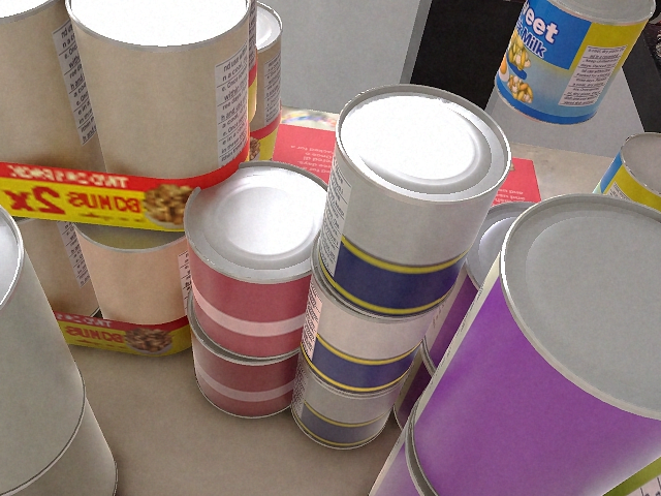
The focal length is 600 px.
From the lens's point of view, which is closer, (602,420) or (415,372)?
(602,420)

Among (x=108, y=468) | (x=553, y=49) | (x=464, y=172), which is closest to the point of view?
(x=464, y=172)

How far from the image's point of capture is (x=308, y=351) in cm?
30.7

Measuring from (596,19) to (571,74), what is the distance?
38 millimetres

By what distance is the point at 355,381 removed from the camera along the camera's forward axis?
11.72 inches

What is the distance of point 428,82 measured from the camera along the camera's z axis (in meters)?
1.022

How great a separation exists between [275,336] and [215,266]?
5.7cm

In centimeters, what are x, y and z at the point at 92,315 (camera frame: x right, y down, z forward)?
(-15.7, 4.5, 39.8)

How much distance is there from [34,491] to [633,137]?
45.4 cm

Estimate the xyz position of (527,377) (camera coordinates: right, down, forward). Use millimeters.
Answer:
(53, 35, 163)

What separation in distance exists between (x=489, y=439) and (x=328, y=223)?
0.099 metres

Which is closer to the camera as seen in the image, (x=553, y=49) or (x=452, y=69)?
(x=553, y=49)

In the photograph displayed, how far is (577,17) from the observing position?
35.2 cm

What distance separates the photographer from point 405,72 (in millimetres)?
1114

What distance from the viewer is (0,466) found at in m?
0.216

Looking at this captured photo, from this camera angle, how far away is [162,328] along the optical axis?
14.25 inches

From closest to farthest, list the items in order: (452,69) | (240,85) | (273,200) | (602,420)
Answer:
(602,420) → (240,85) → (273,200) → (452,69)

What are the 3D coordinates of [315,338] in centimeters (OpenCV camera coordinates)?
(-0.7, 4.3, 29.1)

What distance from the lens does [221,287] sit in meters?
0.274

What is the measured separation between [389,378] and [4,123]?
212 millimetres

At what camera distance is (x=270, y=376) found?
0.330 metres

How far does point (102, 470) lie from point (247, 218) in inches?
5.79

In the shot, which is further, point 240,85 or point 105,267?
point 105,267
